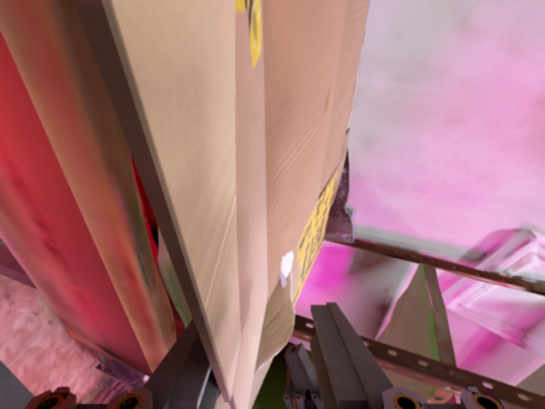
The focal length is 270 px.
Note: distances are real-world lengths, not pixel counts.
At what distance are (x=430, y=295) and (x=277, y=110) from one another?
24.83 inches

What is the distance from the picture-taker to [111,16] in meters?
0.025

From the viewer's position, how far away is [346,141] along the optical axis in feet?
1.742

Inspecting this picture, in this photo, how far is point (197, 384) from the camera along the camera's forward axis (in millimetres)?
79

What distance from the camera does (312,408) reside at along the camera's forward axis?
403 mm

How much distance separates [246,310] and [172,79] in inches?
4.78

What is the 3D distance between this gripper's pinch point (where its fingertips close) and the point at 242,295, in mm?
23

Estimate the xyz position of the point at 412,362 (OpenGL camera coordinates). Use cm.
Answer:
(25.4, -28.7, -49.5)

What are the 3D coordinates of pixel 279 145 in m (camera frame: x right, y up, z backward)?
(0.004, 0.037, -0.169)

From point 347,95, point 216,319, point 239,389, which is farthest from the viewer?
point 347,95

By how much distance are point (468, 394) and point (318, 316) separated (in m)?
0.058

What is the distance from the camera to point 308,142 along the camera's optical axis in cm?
23.2

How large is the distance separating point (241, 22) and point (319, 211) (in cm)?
33.9

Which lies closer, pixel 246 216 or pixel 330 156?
pixel 246 216

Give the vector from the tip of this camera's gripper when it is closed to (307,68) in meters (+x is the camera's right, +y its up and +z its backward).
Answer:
(0.024, 0.146, -0.048)

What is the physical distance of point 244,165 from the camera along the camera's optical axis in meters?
0.100

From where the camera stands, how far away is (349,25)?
249mm

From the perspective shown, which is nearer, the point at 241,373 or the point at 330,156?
the point at 241,373

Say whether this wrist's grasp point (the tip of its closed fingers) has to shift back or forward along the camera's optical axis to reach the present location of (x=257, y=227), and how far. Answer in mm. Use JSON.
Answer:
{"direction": "forward", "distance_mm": 18}

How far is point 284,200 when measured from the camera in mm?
214

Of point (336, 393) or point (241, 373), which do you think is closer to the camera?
point (336, 393)

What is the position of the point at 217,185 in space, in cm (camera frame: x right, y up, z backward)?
(-1.3, 0.5, -6.7)

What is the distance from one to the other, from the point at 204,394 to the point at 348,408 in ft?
0.158

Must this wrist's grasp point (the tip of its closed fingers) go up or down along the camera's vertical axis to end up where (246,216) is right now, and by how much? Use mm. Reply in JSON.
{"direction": "up", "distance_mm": 52}

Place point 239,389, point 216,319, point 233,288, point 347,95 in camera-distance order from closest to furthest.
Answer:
point 216,319 < point 233,288 < point 239,389 < point 347,95

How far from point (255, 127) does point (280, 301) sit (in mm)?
204

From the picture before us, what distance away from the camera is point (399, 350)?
1.682 ft
